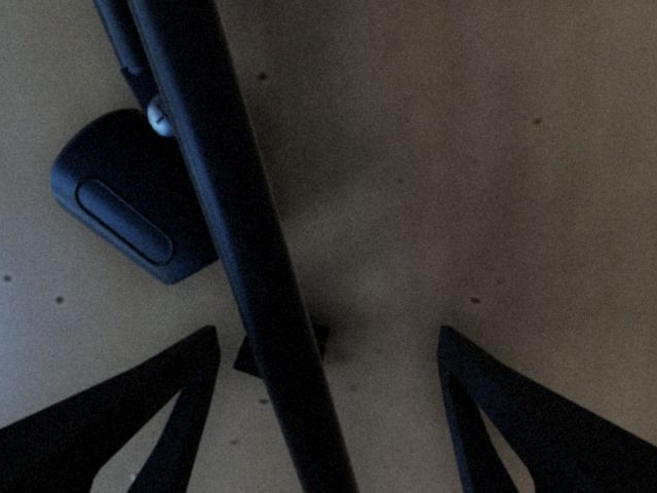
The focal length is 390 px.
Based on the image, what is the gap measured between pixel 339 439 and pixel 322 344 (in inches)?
1.29

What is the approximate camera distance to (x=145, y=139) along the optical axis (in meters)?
0.095

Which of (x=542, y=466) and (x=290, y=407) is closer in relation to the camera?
(x=542, y=466)

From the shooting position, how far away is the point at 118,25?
0.085 meters

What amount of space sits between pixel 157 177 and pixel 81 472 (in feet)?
0.198

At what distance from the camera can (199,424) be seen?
114 millimetres

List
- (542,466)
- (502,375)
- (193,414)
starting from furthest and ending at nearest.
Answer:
(193,414) → (502,375) → (542,466)

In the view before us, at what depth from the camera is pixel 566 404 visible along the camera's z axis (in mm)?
72

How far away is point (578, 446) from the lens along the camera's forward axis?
0.059m

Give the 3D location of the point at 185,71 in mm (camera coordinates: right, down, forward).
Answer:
(-25, -31, 69)

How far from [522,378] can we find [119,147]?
0.105 meters

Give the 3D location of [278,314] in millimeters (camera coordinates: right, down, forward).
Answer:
(-11, 15, 84)

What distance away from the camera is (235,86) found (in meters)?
0.074

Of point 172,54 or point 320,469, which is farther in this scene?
point 320,469

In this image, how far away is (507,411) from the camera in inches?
2.97

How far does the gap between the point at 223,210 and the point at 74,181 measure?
0.136 feet

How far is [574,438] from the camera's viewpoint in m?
0.062
